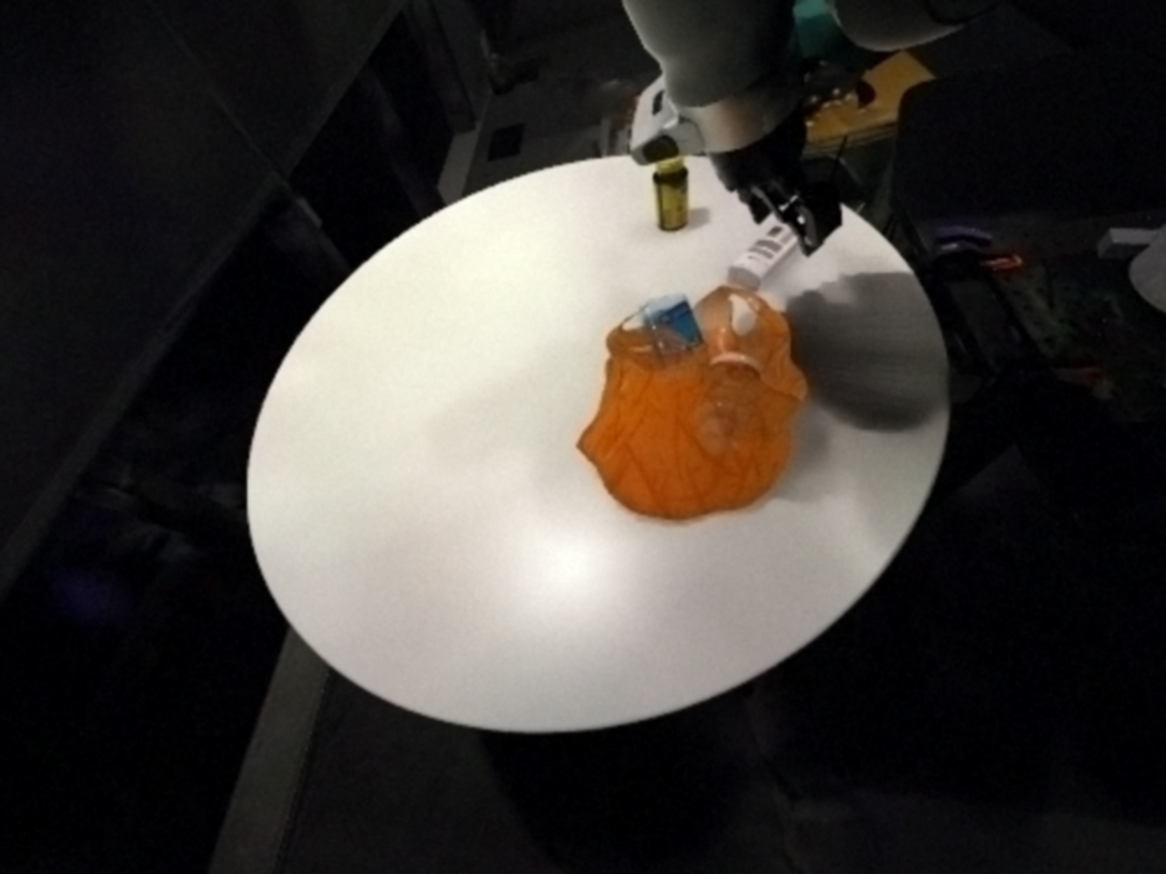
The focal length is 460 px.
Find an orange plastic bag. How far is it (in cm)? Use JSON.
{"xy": [696, 416], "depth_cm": 40.2}
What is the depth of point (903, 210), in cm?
71.1
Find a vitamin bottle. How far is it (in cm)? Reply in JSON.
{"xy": [663, 189], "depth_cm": 64.0}
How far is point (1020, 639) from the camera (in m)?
1.12
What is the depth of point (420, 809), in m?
1.22
